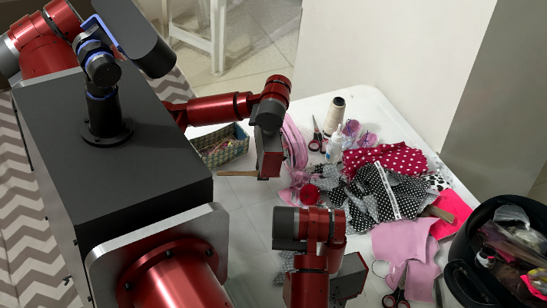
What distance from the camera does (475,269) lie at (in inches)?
51.88

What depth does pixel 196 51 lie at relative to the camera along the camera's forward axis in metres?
3.163

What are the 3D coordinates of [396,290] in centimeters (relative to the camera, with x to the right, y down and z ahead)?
(27.2, 30.2, 134.4)

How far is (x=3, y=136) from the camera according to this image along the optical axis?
8.503 feet

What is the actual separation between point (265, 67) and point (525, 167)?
1495mm

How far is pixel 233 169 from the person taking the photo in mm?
1573

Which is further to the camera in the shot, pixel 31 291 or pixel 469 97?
pixel 31 291

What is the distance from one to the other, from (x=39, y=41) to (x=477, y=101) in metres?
1.079

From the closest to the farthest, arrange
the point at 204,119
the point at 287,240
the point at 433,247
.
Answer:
the point at 287,240, the point at 204,119, the point at 433,247

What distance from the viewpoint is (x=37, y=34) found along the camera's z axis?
1.097 meters

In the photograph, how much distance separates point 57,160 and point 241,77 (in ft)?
7.499

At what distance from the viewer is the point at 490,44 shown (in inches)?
57.24

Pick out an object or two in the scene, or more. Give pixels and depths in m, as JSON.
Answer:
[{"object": "glue bottle", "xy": [333, 154], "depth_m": 1.596}, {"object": "wooden utensil", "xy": [239, 173], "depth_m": 1.496}]

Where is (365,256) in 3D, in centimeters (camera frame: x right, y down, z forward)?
(21.3, 23.9, 141.6)

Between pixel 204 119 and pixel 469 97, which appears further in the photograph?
pixel 469 97

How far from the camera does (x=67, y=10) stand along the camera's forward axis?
3.630 feet

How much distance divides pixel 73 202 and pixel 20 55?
0.463 metres

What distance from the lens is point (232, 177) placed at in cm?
155.2
